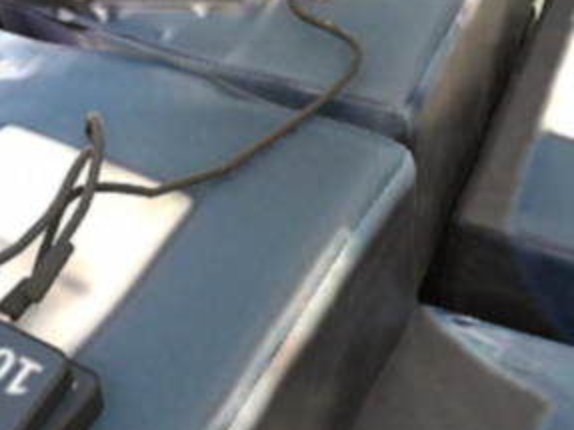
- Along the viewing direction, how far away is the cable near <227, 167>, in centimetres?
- Looks like 47.1 centimeters.
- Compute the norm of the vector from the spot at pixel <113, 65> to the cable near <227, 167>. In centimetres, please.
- Straight line: 9.5 centimeters.
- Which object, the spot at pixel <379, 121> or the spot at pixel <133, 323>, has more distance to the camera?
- The more distant is the spot at pixel <379, 121>.
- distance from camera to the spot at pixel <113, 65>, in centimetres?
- The spot at pixel <113, 65> sits about 52.3 centimeters away.
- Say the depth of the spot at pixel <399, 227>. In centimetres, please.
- Somewhere near 50.6 centimeters.
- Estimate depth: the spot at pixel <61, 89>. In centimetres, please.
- Close to 51.6 centimeters.
